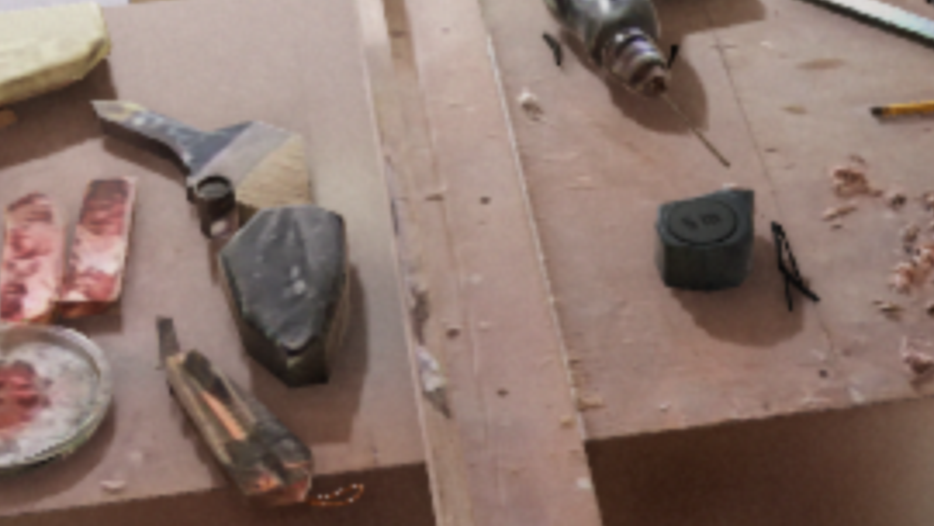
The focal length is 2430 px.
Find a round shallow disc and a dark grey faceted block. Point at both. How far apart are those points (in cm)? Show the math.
Round shallow disc: pixel (19, 410), depth ≈ 169.7 cm
Dark grey faceted block: pixel (302, 278), depth ≈ 174.4 cm
Difference across the image ≈ 21.4 cm
Depth difference = 174.4 - 169.7 = 4.7 cm
Total distance = √(difference across the image² + depth difference²) = √(21.4² + 4.7²) = 21.9 cm
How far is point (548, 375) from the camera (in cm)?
169.2
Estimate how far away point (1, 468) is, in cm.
163.8
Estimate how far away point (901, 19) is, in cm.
202.5
